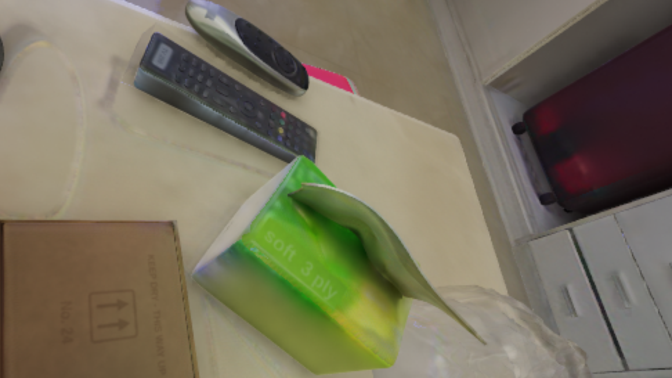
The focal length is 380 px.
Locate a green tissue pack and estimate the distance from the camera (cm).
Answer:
(328, 258), 22.4 cm

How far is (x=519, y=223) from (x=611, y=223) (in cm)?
28.0

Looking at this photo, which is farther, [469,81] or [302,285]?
[469,81]

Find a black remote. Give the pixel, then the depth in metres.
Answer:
[195,83], 0.300 metres

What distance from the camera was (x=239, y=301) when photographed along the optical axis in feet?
0.781

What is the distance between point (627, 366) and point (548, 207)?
0.669 m

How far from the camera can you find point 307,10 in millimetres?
1411

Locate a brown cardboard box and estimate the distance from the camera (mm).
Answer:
[73, 330], 160 mm

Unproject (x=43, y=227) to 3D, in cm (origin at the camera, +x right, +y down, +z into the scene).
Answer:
(-15.1, 1.9, 17.1)

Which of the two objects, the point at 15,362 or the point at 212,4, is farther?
the point at 212,4

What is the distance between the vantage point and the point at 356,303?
0.224m

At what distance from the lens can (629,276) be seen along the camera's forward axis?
4.226 ft

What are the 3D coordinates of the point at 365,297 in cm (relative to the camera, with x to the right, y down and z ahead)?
(1.6, 6.6, 23.0)

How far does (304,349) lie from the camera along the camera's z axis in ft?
0.820

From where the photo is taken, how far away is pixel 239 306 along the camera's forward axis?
0.243m

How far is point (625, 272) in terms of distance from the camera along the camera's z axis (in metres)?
1.298

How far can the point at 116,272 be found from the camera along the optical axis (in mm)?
185

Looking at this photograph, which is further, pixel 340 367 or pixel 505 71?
pixel 505 71

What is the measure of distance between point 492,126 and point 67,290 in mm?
1788

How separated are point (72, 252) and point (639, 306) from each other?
1.502m
